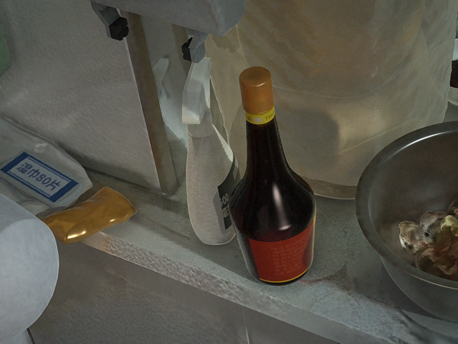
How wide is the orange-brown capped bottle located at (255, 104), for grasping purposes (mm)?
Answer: Close to 32 mm.
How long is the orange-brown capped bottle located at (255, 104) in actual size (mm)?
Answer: About 48 mm, I think.
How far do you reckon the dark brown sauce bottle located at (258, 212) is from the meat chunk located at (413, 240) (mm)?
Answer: Close to 194 mm.
